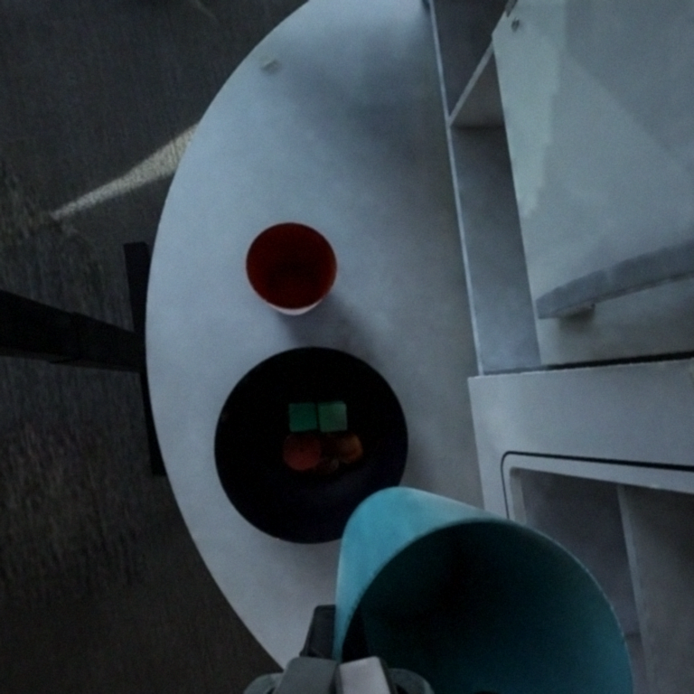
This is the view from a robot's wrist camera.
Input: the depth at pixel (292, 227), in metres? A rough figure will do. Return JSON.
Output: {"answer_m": 0.36}
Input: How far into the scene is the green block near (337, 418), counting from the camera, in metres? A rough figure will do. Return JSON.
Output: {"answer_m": 0.39}
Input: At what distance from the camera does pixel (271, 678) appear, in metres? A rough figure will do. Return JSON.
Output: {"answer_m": 0.09}
